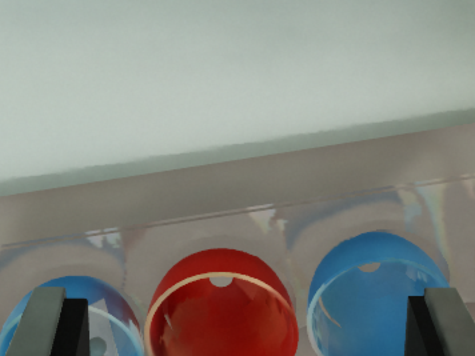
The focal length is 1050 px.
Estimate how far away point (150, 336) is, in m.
0.206
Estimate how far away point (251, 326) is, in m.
0.221
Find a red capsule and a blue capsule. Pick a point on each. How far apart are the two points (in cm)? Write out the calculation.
Red capsule: pixel (242, 319), depth ≈ 22.3 cm
Blue capsule: pixel (366, 346), depth ≈ 21.6 cm
Difference in the image plane ≈ 2.5 cm
Depth difference = 22.3 − 21.6 = 0.7 cm
Total distance = √(difference in the image plane² + depth difference²) = √(2.5² + 0.7²) = 2.6 cm
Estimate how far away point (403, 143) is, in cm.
22.0
